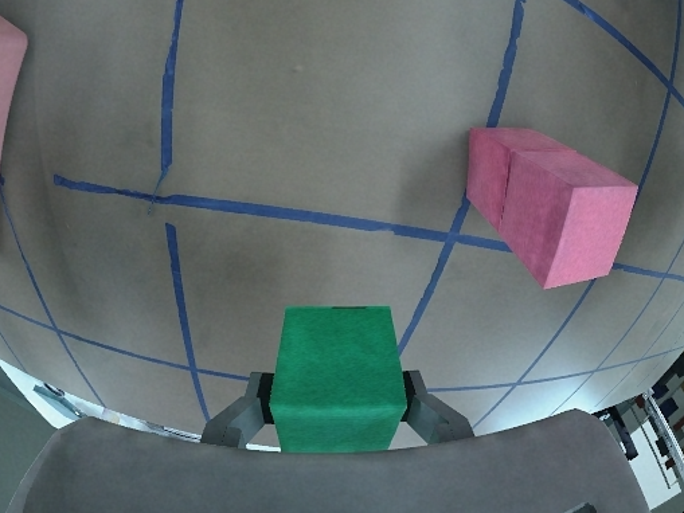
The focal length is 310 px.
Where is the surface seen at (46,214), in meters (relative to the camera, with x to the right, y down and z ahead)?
(-0.308, -0.040, 0.219)

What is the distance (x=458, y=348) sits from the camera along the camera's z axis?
1.162ft

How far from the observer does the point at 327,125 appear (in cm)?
20.5

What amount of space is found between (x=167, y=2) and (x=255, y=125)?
0.119 meters

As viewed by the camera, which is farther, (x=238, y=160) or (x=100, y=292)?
(x=100, y=292)

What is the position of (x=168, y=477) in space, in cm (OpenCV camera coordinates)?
(-4.8, 6.4, 6.4)

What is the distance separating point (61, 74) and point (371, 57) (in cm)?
25.6

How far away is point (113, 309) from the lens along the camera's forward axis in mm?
293

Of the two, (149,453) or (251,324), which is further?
(251,324)

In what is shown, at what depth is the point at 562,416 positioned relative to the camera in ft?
0.278

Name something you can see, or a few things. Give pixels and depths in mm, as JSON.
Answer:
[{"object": "green cube", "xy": [335, 403], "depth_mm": 97}, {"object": "pink block", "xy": [552, 199], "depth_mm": 130}]

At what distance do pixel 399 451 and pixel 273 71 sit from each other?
0.218m

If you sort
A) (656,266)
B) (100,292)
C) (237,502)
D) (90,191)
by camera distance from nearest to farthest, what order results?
(237,502), (90,191), (100,292), (656,266)

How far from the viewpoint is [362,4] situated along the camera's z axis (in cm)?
15.8

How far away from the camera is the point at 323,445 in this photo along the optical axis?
0.379ft

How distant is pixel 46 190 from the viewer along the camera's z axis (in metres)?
0.205

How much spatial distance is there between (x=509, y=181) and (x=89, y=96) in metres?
0.317

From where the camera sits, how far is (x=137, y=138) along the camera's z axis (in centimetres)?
19.5
